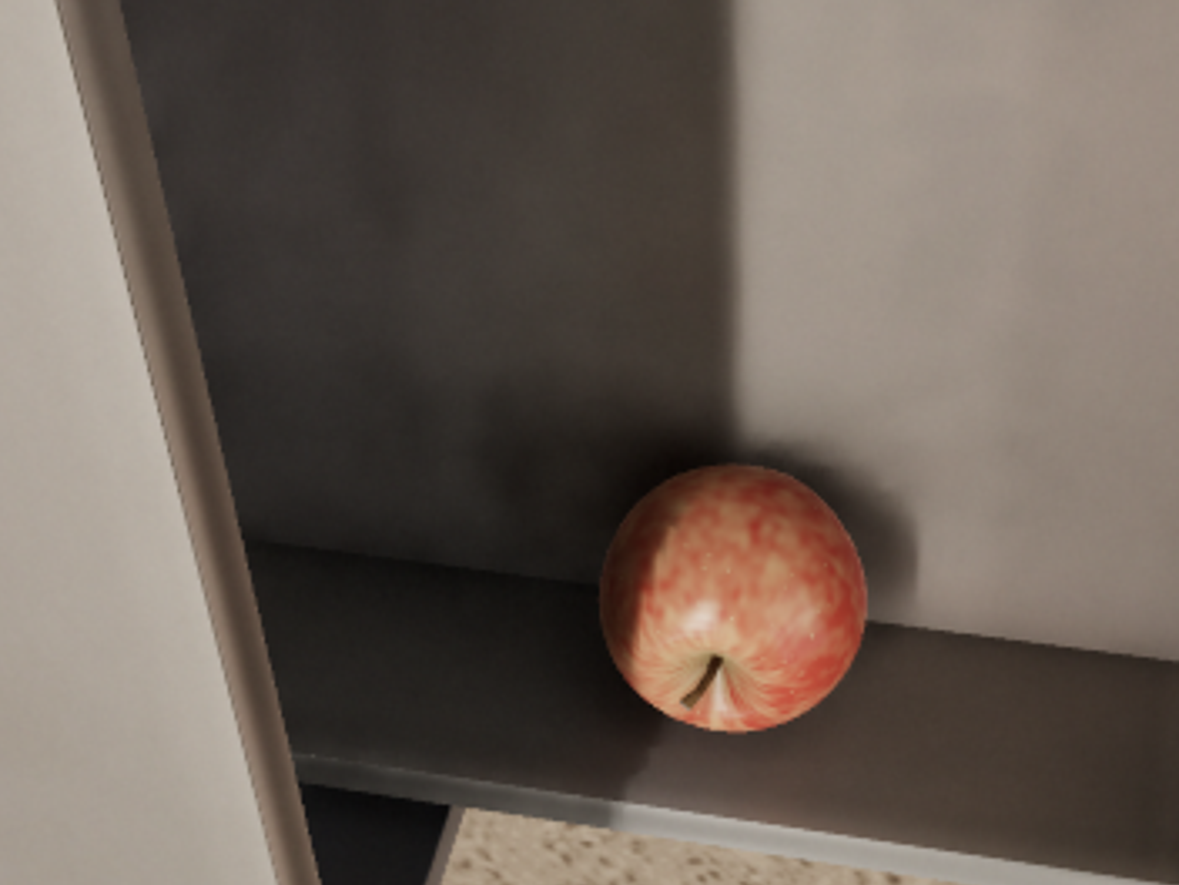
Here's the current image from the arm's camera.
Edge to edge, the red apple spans 8 centimeters.
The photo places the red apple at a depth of 62 centimeters.
